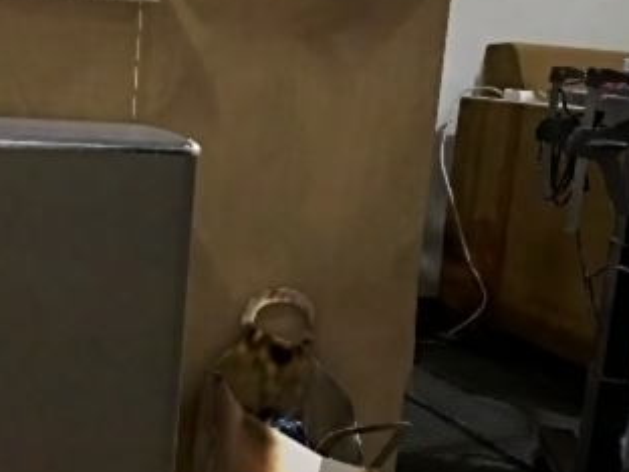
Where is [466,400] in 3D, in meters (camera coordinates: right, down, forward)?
(0.347, 0.385, 2.411)

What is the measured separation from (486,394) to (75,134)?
166.0cm

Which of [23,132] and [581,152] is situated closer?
[23,132]

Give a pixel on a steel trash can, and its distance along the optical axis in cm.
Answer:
(39, 432), 103.5 cm

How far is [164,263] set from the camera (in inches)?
41.48

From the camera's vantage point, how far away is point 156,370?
1.074 meters

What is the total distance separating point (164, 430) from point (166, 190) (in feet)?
0.897

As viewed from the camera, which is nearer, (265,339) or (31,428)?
(31,428)

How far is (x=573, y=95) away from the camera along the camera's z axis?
1672mm

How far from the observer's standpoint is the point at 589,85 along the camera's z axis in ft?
4.859

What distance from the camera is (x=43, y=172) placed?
98.2cm

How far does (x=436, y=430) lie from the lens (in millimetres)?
2184

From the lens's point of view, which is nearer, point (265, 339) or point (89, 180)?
point (89, 180)

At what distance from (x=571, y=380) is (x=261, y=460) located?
167.1 centimetres

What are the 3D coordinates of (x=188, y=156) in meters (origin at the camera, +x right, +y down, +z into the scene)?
(-0.136, -0.086, 1.042)

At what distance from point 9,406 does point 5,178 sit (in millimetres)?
249

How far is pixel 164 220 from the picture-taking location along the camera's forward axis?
41.11 inches

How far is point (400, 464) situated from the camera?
1970mm
